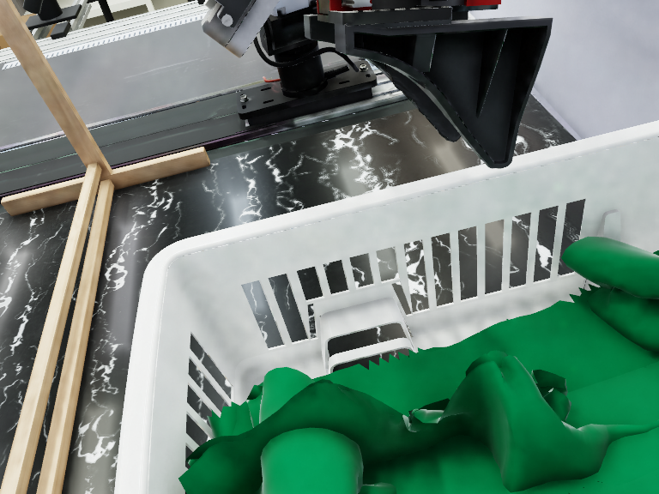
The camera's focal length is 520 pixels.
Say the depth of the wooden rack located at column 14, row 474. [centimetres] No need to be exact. 37 cm
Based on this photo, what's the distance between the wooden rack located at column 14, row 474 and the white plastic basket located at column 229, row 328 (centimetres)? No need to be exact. 18 cm
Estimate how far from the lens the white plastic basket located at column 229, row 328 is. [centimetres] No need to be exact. 40 cm
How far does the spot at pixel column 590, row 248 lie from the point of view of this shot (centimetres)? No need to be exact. 36 cm
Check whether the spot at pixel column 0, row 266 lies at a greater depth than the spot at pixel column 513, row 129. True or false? true
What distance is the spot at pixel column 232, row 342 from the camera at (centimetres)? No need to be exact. 41 cm
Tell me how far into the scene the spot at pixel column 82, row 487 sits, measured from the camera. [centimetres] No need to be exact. 41 cm
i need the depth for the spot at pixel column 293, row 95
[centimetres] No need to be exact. 72 cm
